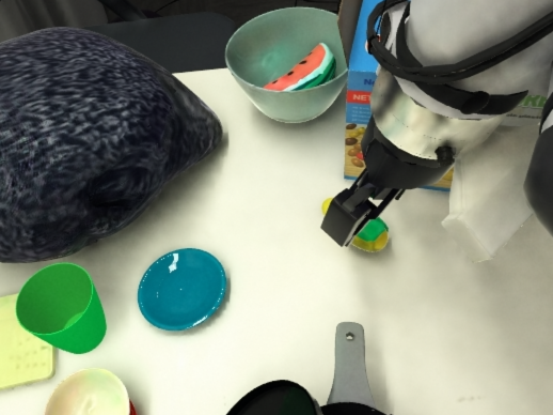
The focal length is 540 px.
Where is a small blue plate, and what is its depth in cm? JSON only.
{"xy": [182, 306], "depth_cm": 57.5}
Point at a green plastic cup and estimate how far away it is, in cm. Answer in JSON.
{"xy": [77, 316], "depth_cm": 59.3}
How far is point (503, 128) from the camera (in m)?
0.380
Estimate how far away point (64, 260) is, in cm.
64.4
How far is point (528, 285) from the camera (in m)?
0.530
